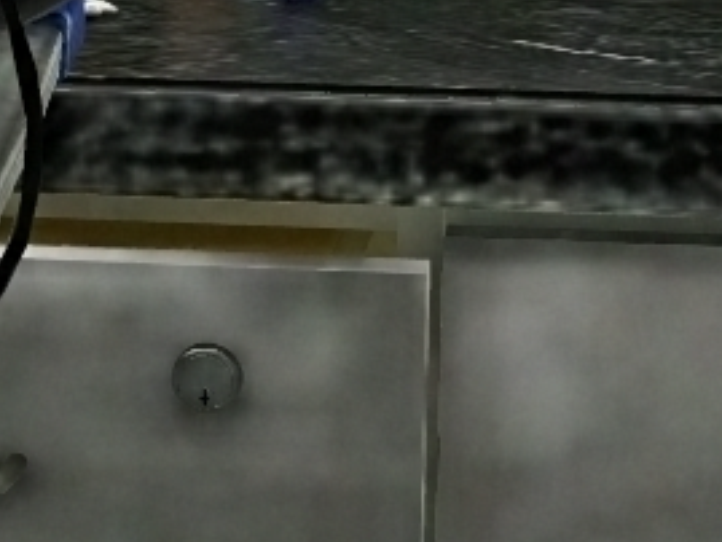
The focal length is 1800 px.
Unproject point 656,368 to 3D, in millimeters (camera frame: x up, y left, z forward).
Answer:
(-37, -112, 677)

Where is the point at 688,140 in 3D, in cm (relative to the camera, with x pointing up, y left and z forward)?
(4.6, -11.7, 64.2)

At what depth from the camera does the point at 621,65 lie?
71.1cm

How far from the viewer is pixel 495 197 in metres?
0.66

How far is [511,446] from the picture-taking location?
69.2 cm

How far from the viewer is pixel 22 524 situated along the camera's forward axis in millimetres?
663

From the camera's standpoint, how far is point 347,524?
649mm

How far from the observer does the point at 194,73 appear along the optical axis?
67.8 cm

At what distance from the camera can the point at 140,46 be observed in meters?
0.74

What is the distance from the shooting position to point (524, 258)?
0.67 m

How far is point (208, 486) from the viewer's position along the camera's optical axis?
2.136 ft
